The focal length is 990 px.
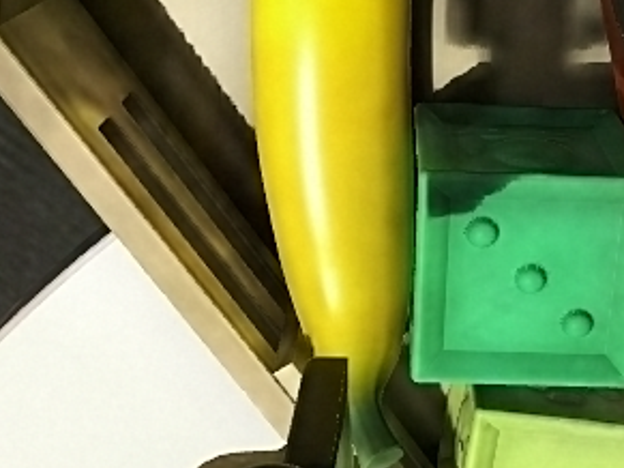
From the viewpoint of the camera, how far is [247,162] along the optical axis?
272mm

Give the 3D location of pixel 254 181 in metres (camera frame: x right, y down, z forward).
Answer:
(-0.016, -0.015, 0.274)

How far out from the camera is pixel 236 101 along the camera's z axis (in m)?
0.265

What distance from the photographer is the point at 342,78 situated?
22.5 cm

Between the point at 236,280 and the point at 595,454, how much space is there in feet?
0.328

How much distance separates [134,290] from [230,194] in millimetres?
45

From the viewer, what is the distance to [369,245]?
0.783ft

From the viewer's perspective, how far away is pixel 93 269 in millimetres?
295

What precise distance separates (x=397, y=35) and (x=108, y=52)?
0.253 feet

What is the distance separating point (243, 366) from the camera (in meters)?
0.241

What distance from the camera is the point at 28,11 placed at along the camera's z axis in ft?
0.755

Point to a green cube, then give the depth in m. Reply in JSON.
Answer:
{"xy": [507, 247], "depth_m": 0.222}

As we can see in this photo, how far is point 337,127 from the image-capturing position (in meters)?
0.229

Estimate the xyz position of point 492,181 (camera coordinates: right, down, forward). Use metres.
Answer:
(0.039, -0.011, 0.212)
